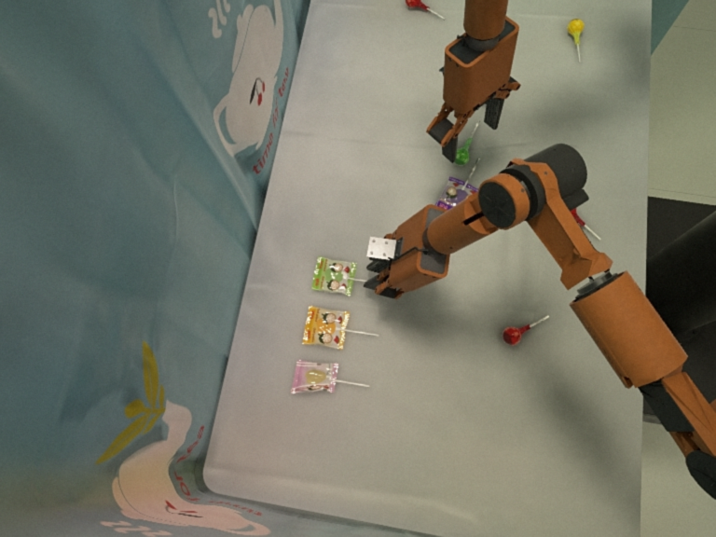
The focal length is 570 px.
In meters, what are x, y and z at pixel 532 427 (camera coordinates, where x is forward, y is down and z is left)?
(0.798, 0.221, -0.243)

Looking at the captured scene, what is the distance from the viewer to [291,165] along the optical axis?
0.93 meters

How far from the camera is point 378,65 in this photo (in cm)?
98.8

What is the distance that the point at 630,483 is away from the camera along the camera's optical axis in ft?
2.53

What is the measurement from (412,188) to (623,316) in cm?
47.0

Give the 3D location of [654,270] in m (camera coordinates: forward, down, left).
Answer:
(1.045, 0.004, -0.539)

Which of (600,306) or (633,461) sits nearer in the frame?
(600,306)

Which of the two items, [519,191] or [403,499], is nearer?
[519,191]

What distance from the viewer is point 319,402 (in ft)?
2.68

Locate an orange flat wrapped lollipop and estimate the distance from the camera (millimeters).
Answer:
(317, 332), 841 millimeters

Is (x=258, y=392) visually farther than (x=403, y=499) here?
Yes

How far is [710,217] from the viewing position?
0.89 metres

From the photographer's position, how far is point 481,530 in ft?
2.49

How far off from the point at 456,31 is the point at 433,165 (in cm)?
26.6

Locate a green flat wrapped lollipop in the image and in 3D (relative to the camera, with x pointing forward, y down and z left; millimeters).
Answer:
(334, 273), at (867, 8, 36)

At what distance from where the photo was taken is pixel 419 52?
99.3 centimetres

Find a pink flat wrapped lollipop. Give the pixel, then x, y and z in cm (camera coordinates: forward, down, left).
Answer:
(315,373), at (82.4, 15.1, 6.1)

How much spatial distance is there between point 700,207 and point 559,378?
2.258 feet

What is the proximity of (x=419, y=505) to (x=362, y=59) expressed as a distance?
2.363 ft

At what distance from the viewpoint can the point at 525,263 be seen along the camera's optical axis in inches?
34.29
